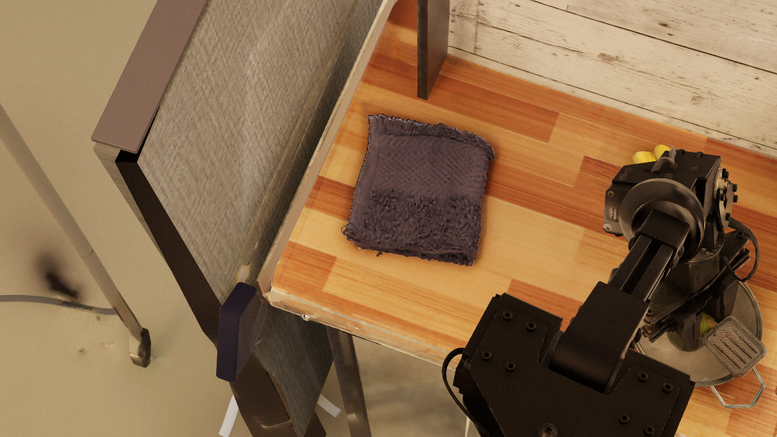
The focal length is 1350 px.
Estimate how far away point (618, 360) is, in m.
0.622
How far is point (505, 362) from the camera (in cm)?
61.5
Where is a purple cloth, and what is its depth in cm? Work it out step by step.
Location: (425, 208)
Edges: (406, 257), (429, 123)
Size in the image = √((429 − 406)² + (257 − 123)²) = 136 px
Actual size ≈ 11.2 cm
Distance from the camera = focal length × actual size ÷ size in the image = 1350 × 11.2 ÷ 136 = 111.2 cm
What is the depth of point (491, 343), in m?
0.621
